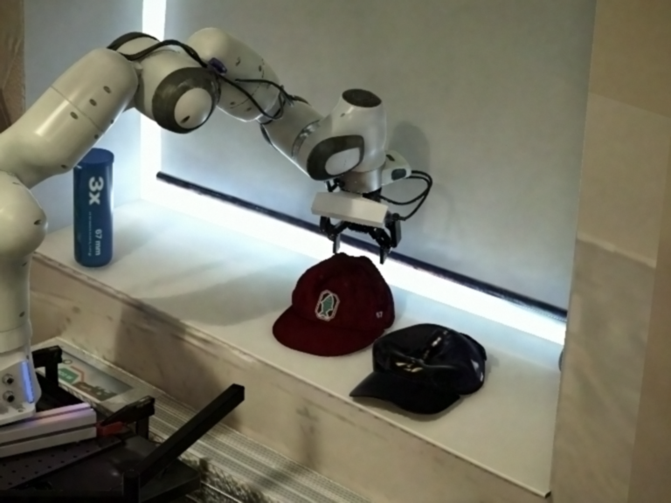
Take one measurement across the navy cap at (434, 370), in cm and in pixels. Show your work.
Physical size ≈ 19.5 cm
Edges: (372, 354), (483, 384)
Size in pixels = √((483 - 372)² + (384 - 354)²) = 115 px
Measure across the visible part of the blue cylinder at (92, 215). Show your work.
Physical size ≈ 7.2 cm
Edges: (73, 215), (112, 215)
Size in pixels = 112 - 73 = 39 px
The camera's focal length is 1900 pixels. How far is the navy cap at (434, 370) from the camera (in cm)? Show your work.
Distance = focal length × physical size / size in pixels = 1900 × 19.5 / 115 = 322.2 cm
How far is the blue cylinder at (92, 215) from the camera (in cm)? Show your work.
Distance = focal length × physical size / size in pixels = 1900 × 7.2 / 39 = 350.8 cm
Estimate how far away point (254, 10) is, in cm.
358.5
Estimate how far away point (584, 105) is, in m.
3.213
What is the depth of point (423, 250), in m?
3.516
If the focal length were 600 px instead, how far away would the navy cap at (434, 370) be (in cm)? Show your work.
Distance = focal length × physical size / size in pixels = 600 × 19.5 / 115 = 101.7 cm
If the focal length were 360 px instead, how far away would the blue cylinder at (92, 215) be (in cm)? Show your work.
Distance = focal length × physical size / size in pixels = 360 × 7.2 / 39 = 66.5 cm
